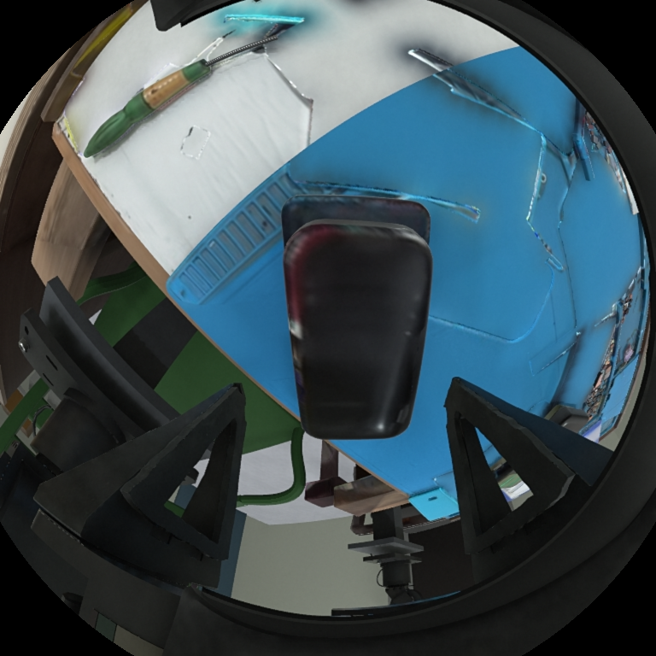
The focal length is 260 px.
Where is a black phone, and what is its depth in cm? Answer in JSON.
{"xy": [355, 319], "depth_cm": 10.0}
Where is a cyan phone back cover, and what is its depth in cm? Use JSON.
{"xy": [426, 504], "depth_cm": 27.5}
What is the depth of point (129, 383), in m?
0.162
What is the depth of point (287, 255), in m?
0.089
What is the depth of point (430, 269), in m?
0.089
